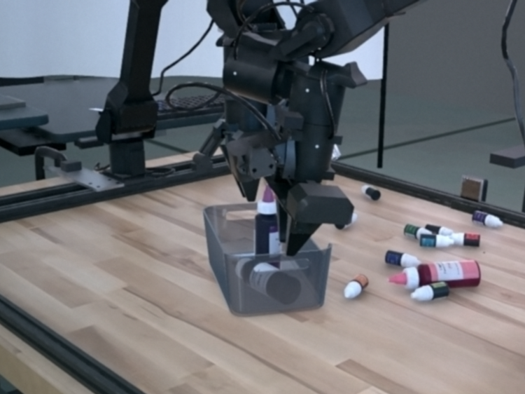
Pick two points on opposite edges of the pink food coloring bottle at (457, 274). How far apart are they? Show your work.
Real size ≈ 8.1 cm
Edge pixels: (418, 277), (480, 273)
Apparent size = √((480 − 418)² + (277 − 273)²) = 62 px
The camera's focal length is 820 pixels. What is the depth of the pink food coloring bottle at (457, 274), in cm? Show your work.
Depth = focal length × real size / apparent size = 820 × 8.1 / 62 = 107.1 cm
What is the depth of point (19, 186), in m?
1.429
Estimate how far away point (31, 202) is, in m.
1.281
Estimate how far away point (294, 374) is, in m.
0.835
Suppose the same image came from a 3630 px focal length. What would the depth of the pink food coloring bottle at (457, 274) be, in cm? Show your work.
Depth = focal length × real size / apparent size = 3630 × 8.1 / 62 = 474.2 cm
